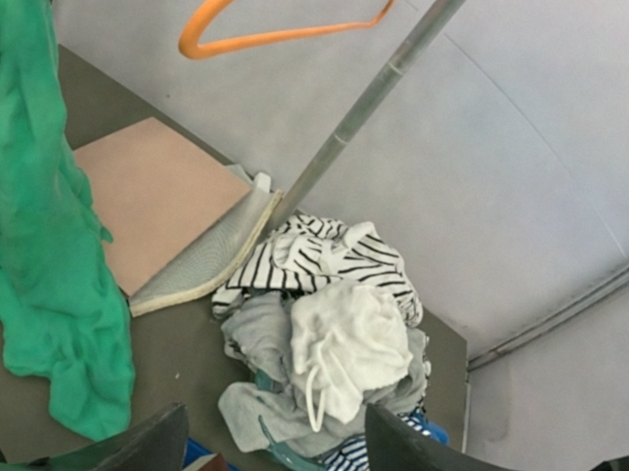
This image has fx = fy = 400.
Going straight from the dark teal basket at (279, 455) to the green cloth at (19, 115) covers 39 cm.
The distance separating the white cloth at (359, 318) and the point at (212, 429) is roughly 22 cm.
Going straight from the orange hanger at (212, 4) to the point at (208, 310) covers 44 cm.
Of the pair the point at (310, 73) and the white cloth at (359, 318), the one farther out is the point at (310, 73).
